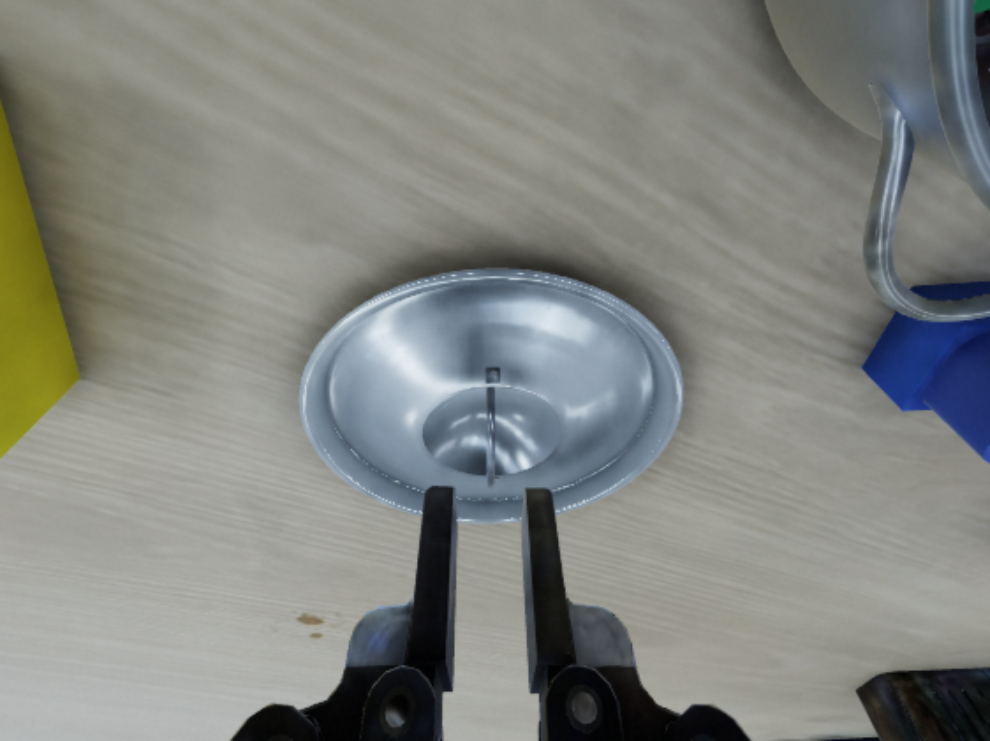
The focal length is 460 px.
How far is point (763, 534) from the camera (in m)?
0.210
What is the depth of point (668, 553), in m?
0.222
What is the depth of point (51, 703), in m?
0.378
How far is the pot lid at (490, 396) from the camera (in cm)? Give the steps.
Physical size ≈ 11.6 cm
Opposite edges: (299, 396), (683, 396)
Apparent size = 683 − 299 = 384 px
Distance from the camera = focal length × physical size ÷ apparent size = 460 × 11.6 ÷ 384 = 13.9 cm
